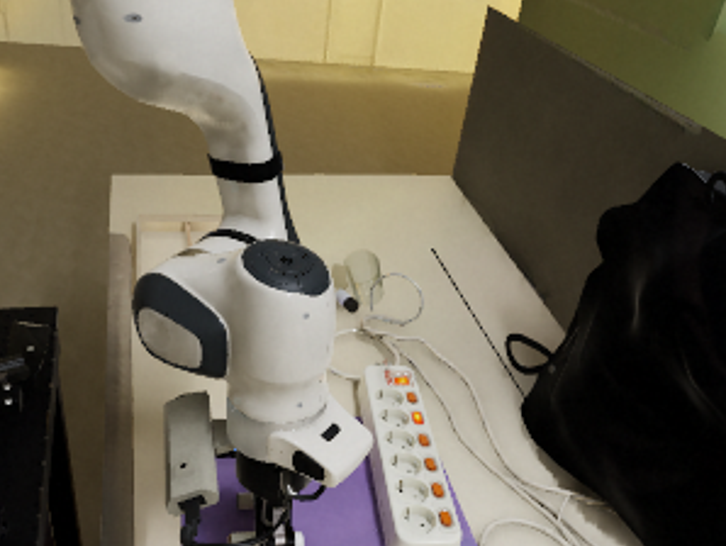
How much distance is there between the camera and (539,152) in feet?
4.40

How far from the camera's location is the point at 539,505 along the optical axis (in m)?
0.83

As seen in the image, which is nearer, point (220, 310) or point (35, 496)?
point (220, 310)

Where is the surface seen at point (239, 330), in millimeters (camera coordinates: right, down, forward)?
(-96, 45, 539)

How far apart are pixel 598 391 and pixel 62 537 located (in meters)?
0.95

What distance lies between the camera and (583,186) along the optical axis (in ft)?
3.88

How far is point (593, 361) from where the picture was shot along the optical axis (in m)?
0.85

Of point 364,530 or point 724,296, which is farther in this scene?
point 364,530

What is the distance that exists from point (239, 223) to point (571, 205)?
73.9 centimetres

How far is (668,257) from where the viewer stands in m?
0.78

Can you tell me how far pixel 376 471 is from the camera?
835 mm

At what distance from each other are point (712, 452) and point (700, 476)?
2.9 centimetres

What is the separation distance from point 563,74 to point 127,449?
95.1 cm

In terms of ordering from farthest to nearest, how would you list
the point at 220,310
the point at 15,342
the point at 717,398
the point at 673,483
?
the point at 15,342 > the point at 673,483 > the point at 717,398 > the point at 220,310

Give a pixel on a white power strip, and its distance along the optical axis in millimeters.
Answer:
[427, 505], 765 millimeters

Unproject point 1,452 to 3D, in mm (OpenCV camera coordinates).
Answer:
(-407, 202, 765)

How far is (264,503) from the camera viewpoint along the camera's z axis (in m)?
0.65

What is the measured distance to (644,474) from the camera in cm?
75.3
